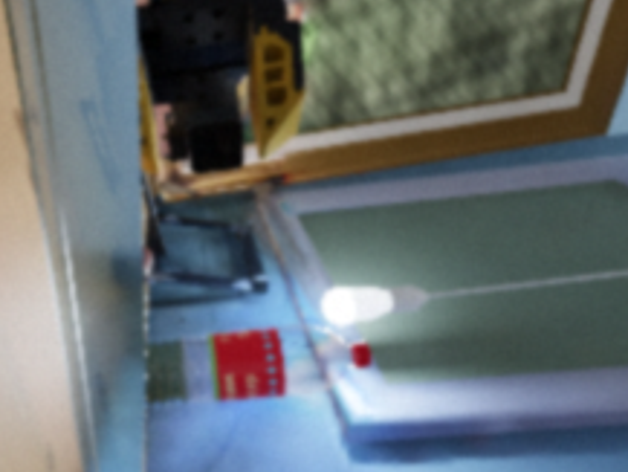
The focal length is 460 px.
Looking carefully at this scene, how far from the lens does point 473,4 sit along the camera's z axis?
1236 millimetres

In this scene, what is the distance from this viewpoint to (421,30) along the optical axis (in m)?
1.22

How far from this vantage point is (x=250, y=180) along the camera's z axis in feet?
4.04

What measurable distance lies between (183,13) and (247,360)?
1.181 feet

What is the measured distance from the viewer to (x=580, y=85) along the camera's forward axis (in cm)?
141.0

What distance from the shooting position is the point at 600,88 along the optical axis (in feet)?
4.66

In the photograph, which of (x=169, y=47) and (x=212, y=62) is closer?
(x=169, y=47)

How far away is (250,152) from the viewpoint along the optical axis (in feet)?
3.96

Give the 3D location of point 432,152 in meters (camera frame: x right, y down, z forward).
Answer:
(0.260, -0.207, 1.359)

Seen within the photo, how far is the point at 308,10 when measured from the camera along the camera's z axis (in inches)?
43.86

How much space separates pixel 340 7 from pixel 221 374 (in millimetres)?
925

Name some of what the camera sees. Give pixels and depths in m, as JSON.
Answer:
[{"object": "plastic bottle", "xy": [169, 369], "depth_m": 0.483}]

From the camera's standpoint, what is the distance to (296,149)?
124.5 centimetres

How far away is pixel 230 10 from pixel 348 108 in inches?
39.63

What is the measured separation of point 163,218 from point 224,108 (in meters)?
0.69

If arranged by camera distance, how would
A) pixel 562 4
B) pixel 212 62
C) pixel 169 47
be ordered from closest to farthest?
1. pixel 169 47
2. pixel 212 62
3. pixel 562 4

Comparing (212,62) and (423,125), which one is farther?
(423,125)

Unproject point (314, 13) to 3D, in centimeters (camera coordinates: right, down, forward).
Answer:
(-2.7, -49.1, 112.1)
